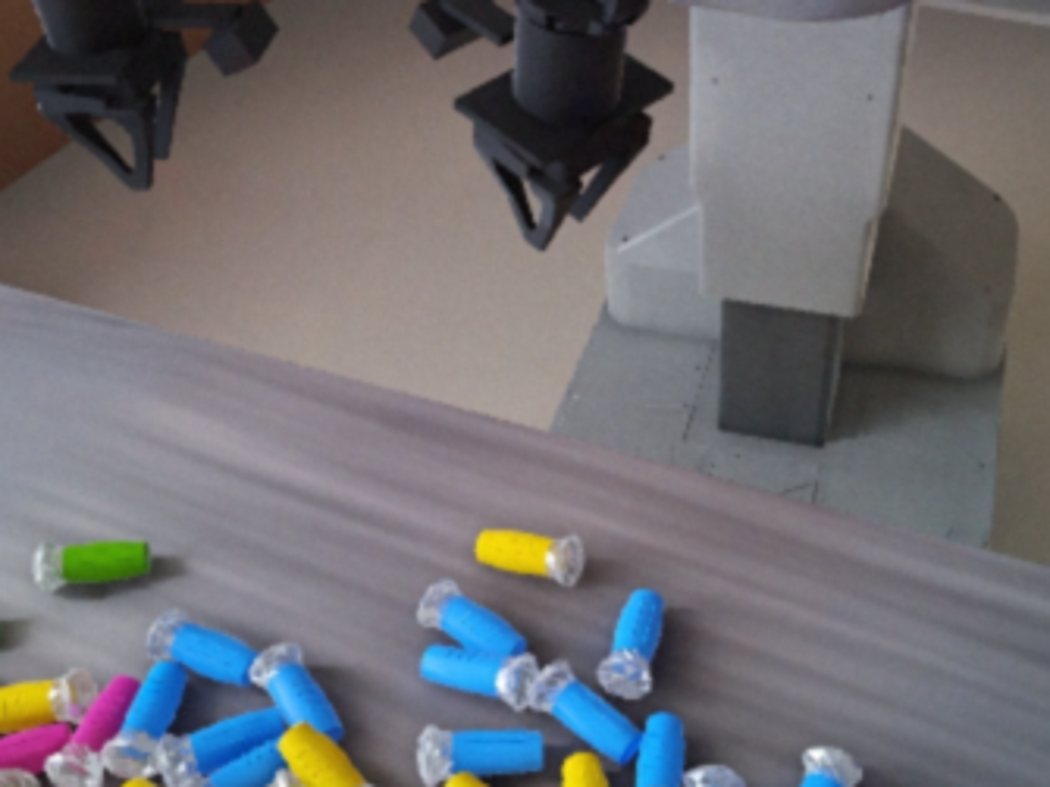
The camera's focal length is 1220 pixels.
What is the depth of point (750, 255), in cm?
119.6
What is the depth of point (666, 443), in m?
1.383
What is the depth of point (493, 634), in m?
0.587
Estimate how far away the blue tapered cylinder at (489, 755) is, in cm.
53.7
